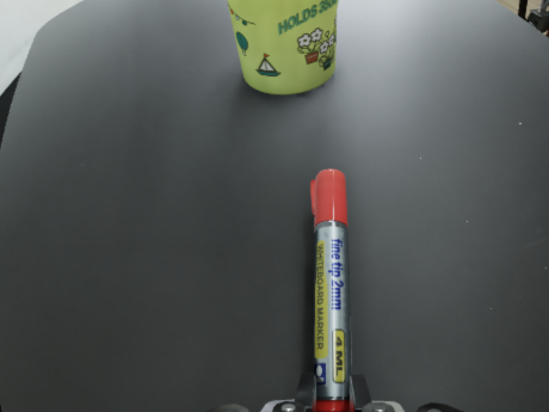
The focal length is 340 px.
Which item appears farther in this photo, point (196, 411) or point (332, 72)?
point (332, 72)

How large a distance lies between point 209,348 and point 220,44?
0.302 m

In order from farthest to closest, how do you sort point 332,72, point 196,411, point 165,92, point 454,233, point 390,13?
point 390,13, point 165,92, point 332,72, point 454,233, point 196,411

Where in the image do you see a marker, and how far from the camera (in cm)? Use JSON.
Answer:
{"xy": [331, 320], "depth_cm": 14.5}

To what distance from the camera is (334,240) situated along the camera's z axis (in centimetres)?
16.7

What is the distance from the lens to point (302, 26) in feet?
0.743

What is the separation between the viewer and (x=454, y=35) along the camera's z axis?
0.321 meters

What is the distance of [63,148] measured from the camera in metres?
0.298

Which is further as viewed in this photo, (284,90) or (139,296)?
(284,90)

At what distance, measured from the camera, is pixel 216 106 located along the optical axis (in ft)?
0.942

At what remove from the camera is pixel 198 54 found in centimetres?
34.1

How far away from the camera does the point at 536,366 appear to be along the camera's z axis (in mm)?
143

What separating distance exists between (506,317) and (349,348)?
106mm

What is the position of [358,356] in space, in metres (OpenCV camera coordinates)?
(0.044, 0.080, 0.167)

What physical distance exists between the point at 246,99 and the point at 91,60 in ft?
0.865

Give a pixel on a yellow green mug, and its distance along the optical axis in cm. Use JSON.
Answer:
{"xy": [287, 10], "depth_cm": 21.3}

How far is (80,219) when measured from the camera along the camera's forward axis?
0.247 m

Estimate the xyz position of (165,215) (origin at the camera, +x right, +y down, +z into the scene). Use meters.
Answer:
(-0.077, 0.005, 0.234)

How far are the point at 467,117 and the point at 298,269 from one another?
0.622 ft
